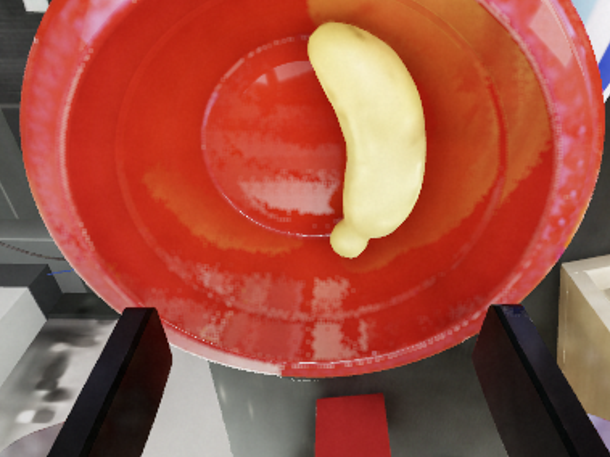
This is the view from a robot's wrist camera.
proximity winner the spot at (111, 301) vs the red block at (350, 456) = The spot at (111, 301).
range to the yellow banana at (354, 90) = 12.4cm.
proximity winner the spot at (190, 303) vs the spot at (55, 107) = The spot at (55, 107).
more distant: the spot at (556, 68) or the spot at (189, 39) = The spot at (189, 39).
